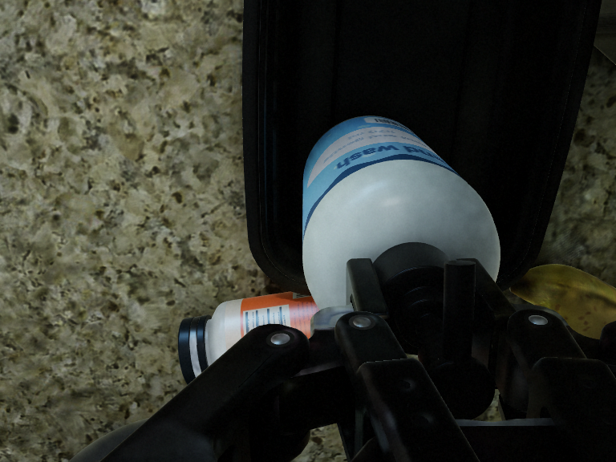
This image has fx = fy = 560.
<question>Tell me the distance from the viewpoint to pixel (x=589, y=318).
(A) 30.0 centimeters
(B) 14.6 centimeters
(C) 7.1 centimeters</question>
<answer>(A)</answer>
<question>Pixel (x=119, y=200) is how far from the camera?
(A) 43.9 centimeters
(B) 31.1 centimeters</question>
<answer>(B)</answer>
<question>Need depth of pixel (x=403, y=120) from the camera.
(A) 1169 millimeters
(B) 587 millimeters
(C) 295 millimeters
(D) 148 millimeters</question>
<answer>(C)</answer>
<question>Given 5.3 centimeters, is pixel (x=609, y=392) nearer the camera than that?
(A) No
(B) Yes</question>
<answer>(A)</answer>
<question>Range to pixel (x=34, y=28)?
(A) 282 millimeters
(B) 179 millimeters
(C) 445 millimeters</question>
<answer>(A)</answer>
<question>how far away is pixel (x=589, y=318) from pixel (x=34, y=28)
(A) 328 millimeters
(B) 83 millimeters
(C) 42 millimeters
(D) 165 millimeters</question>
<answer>(A)</answer>
